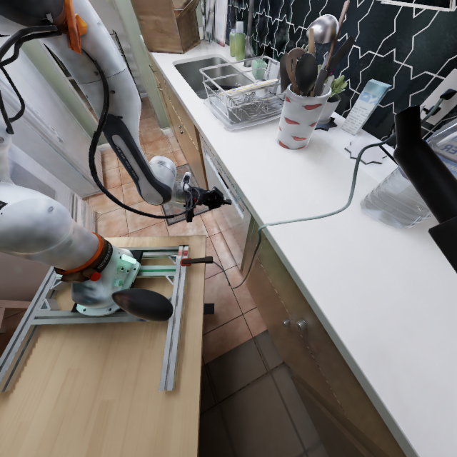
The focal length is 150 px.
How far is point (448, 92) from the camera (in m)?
0.44
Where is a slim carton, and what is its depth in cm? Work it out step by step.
Pixel: (373, 95)
Opposite edges: (357, 100), (373, 112)
Size in pixels = √((373 − 357)² + (112 − 100)²) = 20 px
Physical size ≈ 7.5 cm
Distance from the camera = focal length × physical size / size in pixels = 150 × 7.5 / 20 = 56.2 cm
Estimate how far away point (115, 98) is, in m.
0.33
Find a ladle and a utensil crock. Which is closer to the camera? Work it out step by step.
Ladle: pixel (320, 29), depth ≈ 44.1 cm
Utensil crock: pixel (295, 123), depth ≈ 53.8 cm
Depths: 44.1 < 53.8
Closer to the camera: ladle
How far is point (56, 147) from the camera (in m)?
1.32
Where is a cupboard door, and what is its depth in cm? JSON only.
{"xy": [303, 363], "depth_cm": 61.6}
